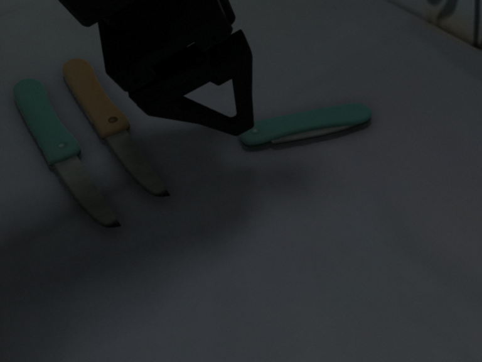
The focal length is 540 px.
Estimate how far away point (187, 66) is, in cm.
28.2
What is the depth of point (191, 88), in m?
0.287
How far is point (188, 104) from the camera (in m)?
0.313
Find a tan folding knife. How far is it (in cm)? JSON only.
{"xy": [85, 80], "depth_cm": 41.4}
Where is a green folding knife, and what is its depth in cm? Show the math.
Location: (273, 132)
Edges: (239, 138), (371, 112)
Size in the image = √((371 − 239)² + (138 − 112)²) = 135 px
Actual size ≈ 10.0 cm
Depth = focal length × actual size ÷ size in the image = 540 × 10.0 ÷ 135 = 40.0 cm
